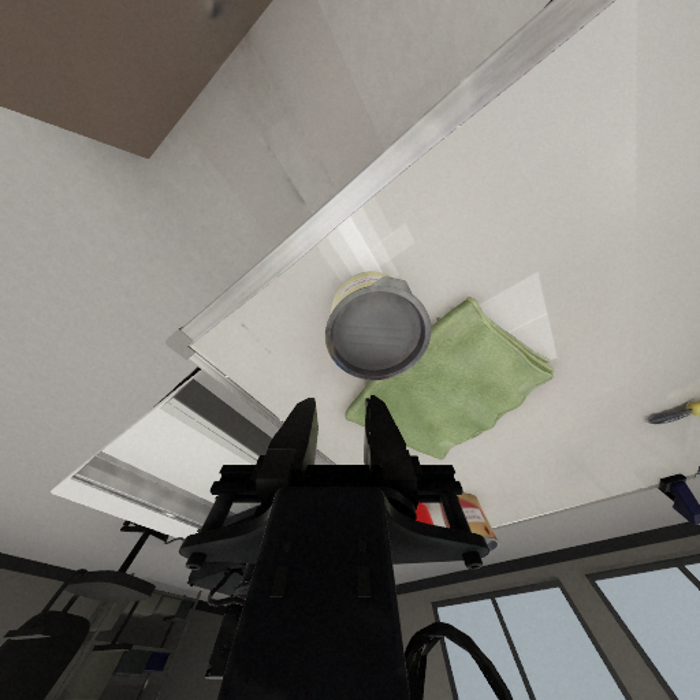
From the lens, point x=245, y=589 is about 247 millimeters away.
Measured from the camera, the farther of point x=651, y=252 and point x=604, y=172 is point x=651, y=252.
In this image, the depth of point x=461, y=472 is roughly 309 millimeters.
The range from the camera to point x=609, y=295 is 178 millimeters.
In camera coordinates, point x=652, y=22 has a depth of 107 millimeters.
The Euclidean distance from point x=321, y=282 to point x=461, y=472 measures 332 millimeters.
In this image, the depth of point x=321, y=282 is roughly 169 millimeters.
